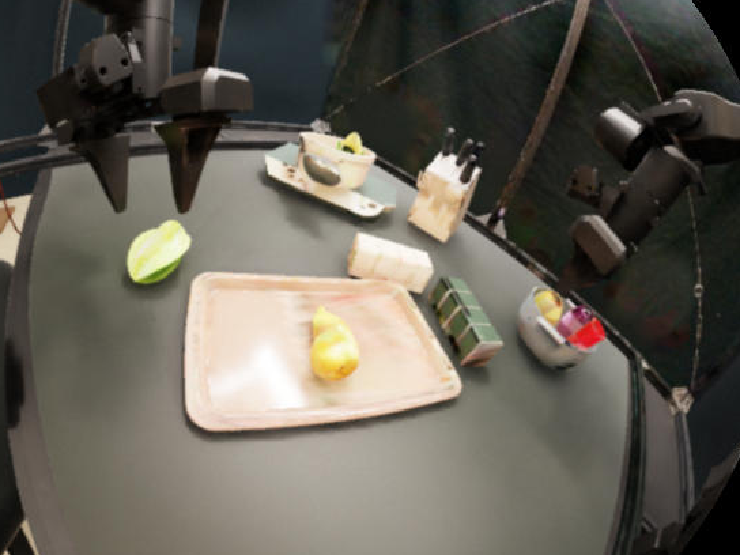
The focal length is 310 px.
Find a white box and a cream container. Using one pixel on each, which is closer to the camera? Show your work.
White box: at (372, 260), depth ≈ 32.9 cm
Cream container: at (344, 174), depth ≈ 43.1 cm
Comparison: 32.9 < 43.1
Closer: white box
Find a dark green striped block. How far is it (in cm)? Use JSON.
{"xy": [464, 336], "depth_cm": 27.5}
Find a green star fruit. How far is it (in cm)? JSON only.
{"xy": [154, 245], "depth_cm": 23.6}
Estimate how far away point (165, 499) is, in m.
0.122
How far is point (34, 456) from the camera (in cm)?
10.1
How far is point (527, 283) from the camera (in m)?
0.479
